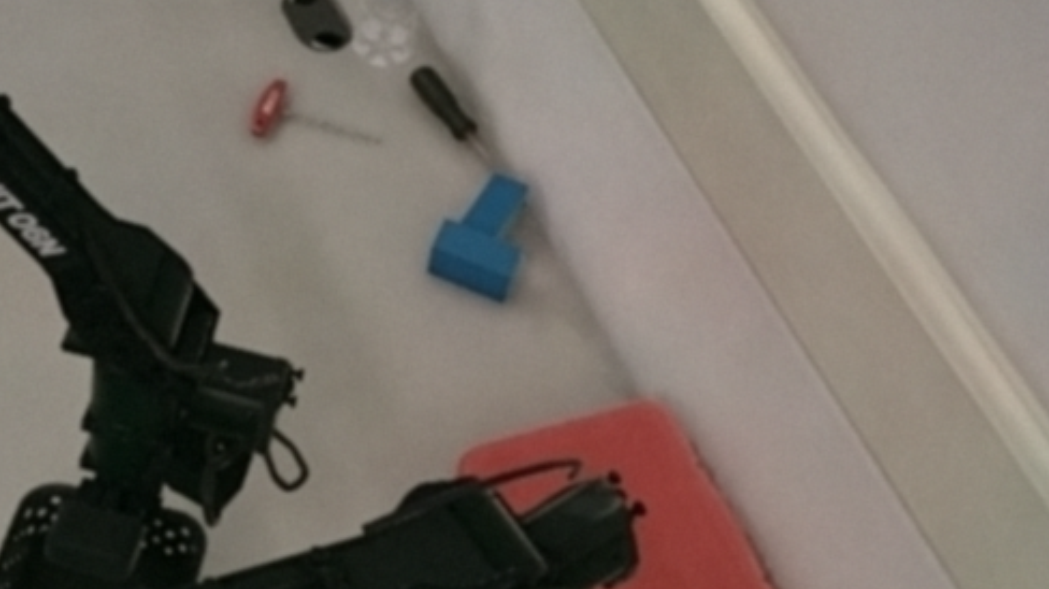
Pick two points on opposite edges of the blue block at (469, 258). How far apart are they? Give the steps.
True span ≈ 8.3 cm
Edge pixels: (432, 243), (514, 277)
Span in the image = √((514 − 432)² + (277 − 243)²) = 89 px
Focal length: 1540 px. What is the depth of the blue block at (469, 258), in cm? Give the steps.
Distance from the camera = focal length × true span ÷ span in the image = 1540 × 8.3 ÷ 89 = 143.6 cm
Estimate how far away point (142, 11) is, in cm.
159.6
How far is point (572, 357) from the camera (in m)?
1.463
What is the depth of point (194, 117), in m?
1.533
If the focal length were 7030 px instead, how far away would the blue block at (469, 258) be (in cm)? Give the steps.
Distance from the camera = focal length × true span ÷ span in the image = 7030 × 8.3 ÷ 89 = 655.6 cm
